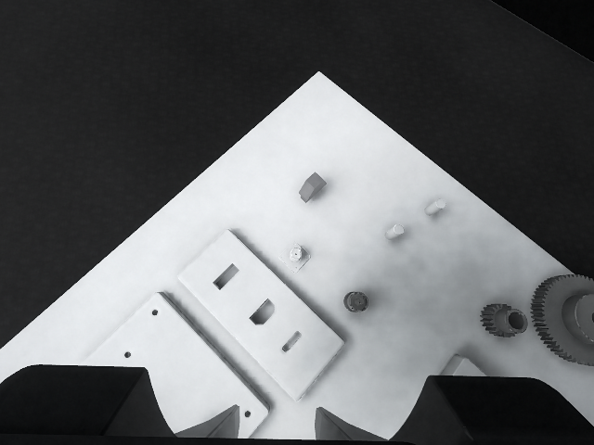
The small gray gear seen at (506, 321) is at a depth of 207 millimetres.
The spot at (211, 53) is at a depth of 283 millimetres.
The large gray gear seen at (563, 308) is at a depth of 222 millimetres.
